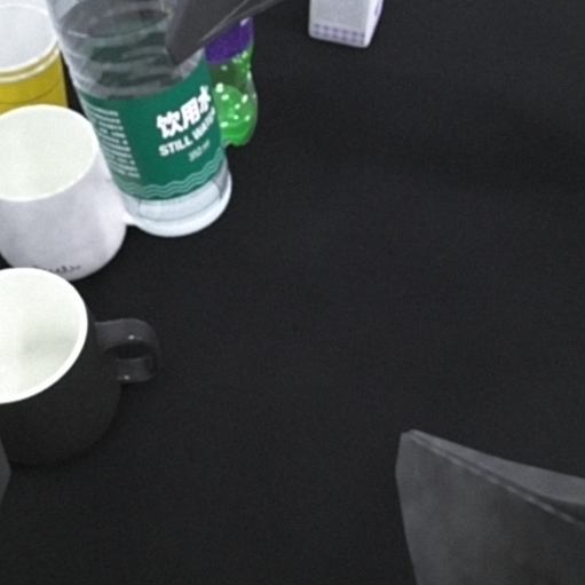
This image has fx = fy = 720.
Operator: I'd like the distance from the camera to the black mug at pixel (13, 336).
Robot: about 45.6 cm
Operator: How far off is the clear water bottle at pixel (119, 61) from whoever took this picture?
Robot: about 27.7 cm
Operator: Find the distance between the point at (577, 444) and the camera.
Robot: about 45.4 cm
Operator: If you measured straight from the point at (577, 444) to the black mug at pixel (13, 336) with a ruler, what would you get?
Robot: about 36.4 cm
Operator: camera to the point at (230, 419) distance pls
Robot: about 45.6 cm
